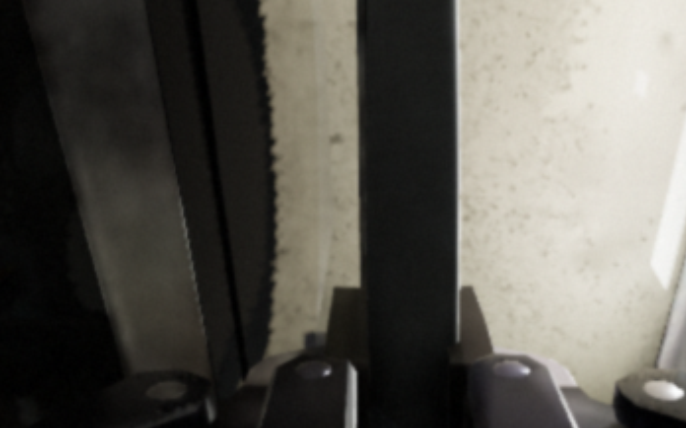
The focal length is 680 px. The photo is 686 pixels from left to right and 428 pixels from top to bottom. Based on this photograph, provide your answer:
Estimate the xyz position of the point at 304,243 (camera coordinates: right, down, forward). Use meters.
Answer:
(-0.018, 0.014, 0.319)

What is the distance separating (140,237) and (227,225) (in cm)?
3.6

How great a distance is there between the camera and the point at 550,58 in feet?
1.649

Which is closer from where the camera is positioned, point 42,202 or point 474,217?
point 42,202

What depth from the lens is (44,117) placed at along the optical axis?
0.133 metres

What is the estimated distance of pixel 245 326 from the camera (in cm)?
20.1

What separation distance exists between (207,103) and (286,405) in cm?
9.6

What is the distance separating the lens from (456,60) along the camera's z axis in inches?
4.20

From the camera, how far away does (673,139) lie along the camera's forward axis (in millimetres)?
527

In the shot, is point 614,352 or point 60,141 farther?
point 614,352

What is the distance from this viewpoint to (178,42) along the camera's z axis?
0.145 m

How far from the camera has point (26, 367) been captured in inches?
6.47

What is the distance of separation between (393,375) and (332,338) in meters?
0.012

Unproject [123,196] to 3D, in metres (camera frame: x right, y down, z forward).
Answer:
(-0.045, -0.003, 0.142)

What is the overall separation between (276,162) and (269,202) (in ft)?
0.066

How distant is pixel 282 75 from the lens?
0.856 feet

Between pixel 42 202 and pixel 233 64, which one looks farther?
pixel 233 64

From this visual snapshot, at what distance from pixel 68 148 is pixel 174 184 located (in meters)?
0.021

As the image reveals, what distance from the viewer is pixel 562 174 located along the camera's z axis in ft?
1.799

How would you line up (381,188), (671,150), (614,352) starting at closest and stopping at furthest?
1. (381,188)
2. (671,150)
3. (614,352)

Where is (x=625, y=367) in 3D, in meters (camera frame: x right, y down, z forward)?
(0.277, 0.150, 0.646)

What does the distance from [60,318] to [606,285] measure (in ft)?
1.760

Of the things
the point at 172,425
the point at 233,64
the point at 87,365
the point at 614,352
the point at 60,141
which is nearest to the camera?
the point at 172,425
